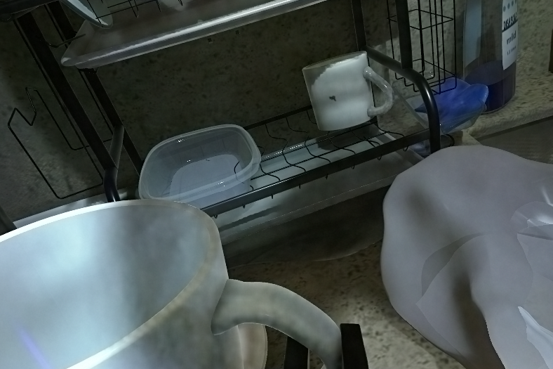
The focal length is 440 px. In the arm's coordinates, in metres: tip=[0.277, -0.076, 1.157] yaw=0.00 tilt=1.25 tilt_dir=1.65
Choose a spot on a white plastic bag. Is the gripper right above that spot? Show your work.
White plastic bag: at (541, 324)
Where the gripper would land: below the image
Offset right in the image ≈ 0.159 m
Offset up in the image ≈ 0.170 m
Image right, in the arm's axes = (cos(yaw), sin(yaw)) = (cos(0.00), sin(0.00)) = (1.000, 0.000)
Image up, in the arm's axes = (-sin(yaw), cos(yaw)) = (0.000, 1.000)
Move = offset right × image right + offset up × image up = 0.159 × (1.000, 0.000) + 0.170 × (0.000, 1.000) = (0.159, 0.170) m
New position = tip + move = (0.277, -0.076) + (0.159, 0.170) = (0.436, 0.094) m
Distance to move = √(0.159² + 0.170²) = 0.233 m
Lined up (within 0.02 m)? 0.233 ≥ 0.02, so no
